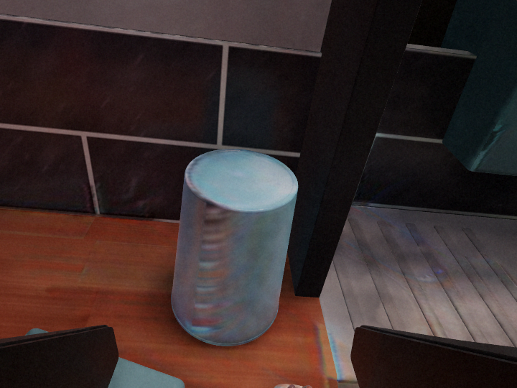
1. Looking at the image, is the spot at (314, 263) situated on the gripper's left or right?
Right, I think.
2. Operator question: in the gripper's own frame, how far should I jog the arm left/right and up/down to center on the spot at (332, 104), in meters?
The gripper should go 0.034 m right and 0.049 m up.
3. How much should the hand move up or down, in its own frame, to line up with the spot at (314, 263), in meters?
Move the gripper 0.016 m down.
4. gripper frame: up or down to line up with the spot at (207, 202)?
To aim directly at the spot at (207, 202), the end effector must shift, in its own frame, up.
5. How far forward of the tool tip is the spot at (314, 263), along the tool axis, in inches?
Approx. 2.2 in.
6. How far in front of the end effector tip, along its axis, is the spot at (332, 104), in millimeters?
Looks like 60 mm.
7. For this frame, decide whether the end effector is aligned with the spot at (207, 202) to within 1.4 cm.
Nope.
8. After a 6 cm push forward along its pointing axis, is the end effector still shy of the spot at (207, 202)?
Nope.
